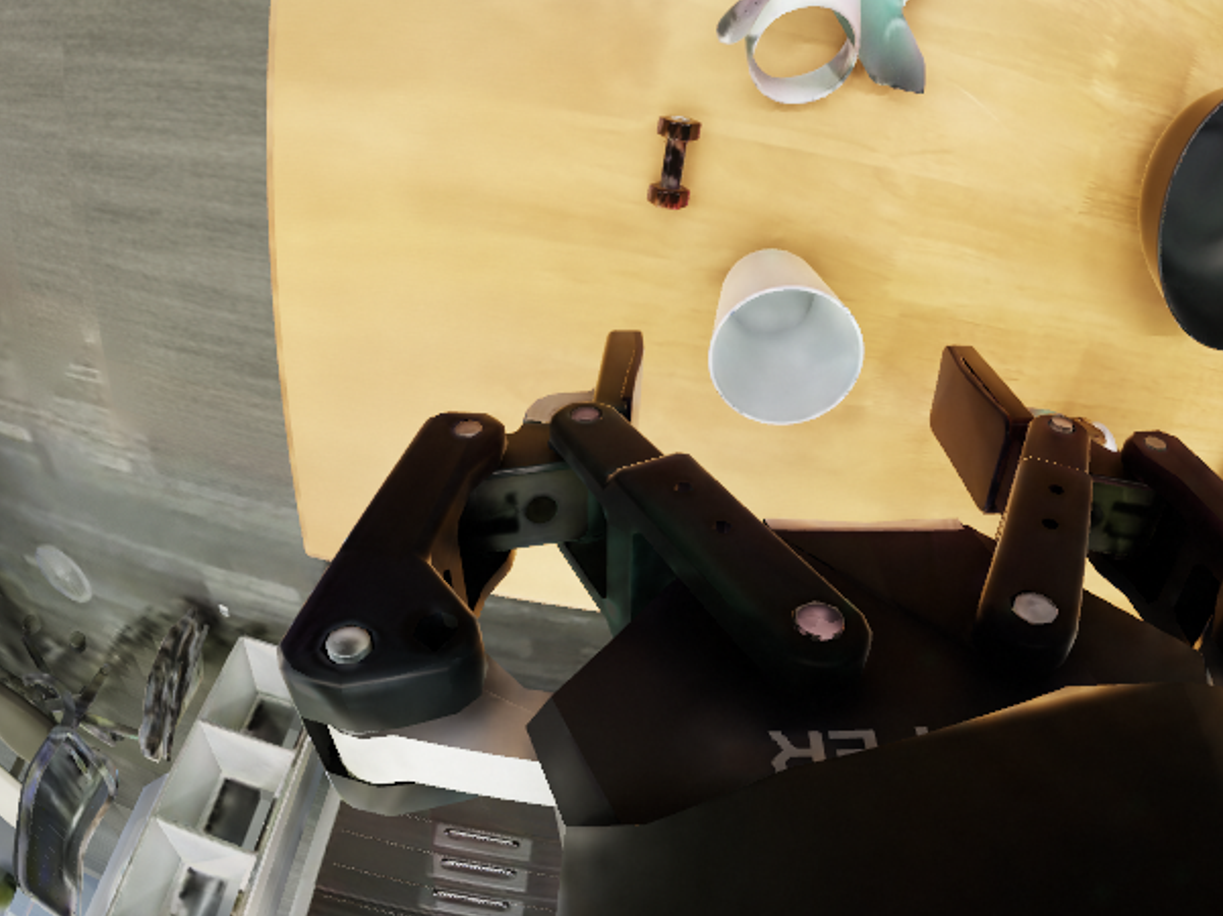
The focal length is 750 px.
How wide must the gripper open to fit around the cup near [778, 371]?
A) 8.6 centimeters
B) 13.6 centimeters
A
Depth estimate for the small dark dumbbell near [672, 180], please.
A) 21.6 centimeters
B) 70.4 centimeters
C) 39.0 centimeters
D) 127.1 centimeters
C
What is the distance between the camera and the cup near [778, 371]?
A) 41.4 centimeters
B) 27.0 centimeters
A
